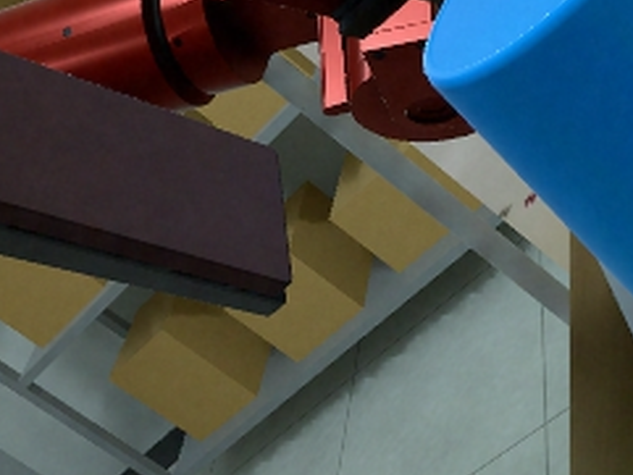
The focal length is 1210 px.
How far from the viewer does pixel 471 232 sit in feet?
2.894

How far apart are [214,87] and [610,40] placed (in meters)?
0.409

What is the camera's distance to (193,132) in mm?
138

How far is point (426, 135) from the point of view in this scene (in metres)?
0.480

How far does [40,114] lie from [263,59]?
1.358 ft

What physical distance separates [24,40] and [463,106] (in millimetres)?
422

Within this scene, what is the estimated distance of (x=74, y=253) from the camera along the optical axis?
0.124 meters

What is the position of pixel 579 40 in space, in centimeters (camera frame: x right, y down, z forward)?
(2.5, -1.9, 11.4)

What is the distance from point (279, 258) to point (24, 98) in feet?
0.108

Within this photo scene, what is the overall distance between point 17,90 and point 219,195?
0.98 inches

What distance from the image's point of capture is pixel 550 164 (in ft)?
0.414

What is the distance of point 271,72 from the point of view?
829 millimetres

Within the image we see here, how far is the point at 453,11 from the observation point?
0.142 meters

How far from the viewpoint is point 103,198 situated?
4.91 inches

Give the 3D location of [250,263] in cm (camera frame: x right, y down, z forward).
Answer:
(-0.7, 0.3, 13.3)

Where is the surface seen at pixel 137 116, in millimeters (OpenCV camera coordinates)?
(-20, -13, 134)

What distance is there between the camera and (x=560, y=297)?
0.907m
